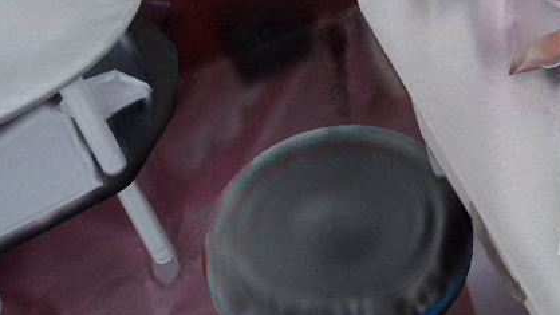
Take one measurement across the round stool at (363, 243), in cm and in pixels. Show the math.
Actual size ≈ 32.8 cm
Opposite edges: (202, 243), (472, 243)
Size in the image = 472 - 202 = 270 px
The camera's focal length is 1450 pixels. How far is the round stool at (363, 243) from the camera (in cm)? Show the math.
Depth = focal length * actual size / size in the image = 1450 * 32.8 / 270 = 176.1 cm
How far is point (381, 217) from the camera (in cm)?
173.8
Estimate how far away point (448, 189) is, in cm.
174.2
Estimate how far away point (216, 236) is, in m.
1.773
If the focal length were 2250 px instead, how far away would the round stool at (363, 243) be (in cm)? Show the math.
Depth = focal length * actual size / size in the image = 2250 * 32.8 / 270 = 273.3 cm
